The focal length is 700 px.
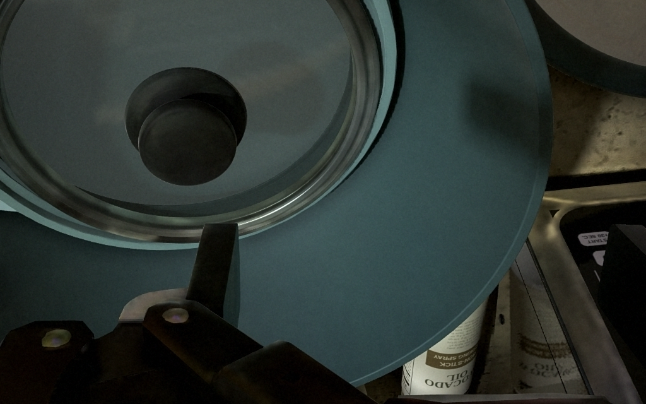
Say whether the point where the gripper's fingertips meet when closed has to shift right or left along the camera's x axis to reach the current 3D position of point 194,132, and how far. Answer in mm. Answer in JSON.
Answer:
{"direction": "left", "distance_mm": 79}

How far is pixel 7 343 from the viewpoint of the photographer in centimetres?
10.8

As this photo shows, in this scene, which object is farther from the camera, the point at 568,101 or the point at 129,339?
the point at 568,101

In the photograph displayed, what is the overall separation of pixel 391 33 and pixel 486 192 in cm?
8.7

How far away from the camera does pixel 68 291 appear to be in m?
0.383

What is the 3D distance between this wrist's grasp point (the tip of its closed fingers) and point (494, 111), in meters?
0.153

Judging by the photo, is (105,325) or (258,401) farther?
(105,325)

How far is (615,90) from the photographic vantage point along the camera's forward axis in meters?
0.384

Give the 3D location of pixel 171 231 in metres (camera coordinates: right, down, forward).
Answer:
(-0.084, 0.017, 0.388)

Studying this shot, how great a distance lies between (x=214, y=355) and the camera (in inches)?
4.14

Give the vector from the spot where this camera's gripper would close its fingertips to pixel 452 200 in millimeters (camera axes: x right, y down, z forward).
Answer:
(42, -10, 176)

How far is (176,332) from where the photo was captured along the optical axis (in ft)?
0.364

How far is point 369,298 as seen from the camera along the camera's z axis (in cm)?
38.4

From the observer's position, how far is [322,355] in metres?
0.382

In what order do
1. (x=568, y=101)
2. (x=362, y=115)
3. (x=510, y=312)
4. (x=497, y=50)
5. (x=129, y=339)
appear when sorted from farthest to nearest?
(x=510, y=312) → (x=568, y=101) → (x=362, y=115) → (x=497, y=50) → (x=129, y=339)

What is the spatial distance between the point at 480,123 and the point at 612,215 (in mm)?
119

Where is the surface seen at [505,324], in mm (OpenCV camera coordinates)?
(121, 81, 464)

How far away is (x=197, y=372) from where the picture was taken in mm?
102

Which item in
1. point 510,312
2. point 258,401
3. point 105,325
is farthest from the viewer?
point 510,312

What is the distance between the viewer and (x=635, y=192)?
40.7 cm

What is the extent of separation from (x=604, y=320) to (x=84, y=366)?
0.285 metres

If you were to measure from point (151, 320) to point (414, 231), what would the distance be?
10.65 inches

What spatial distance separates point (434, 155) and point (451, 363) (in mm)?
181

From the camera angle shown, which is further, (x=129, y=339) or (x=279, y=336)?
(x=279, y=336)

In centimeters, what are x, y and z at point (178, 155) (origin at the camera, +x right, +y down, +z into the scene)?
(-6.4, -2.0, 30.9)

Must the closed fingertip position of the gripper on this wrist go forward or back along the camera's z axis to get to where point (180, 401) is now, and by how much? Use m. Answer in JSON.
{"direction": "back", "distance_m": 0.060}

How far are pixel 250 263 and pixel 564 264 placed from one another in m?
0.176
